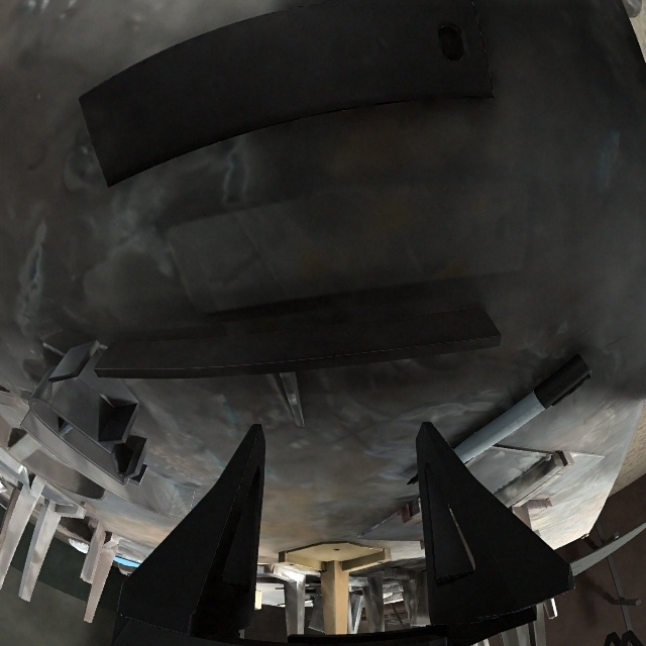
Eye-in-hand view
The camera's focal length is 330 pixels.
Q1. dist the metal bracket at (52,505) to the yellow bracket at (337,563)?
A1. 480 mm

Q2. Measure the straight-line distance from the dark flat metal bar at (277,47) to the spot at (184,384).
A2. 174 mm

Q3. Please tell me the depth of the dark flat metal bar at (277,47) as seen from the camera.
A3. 82 mm

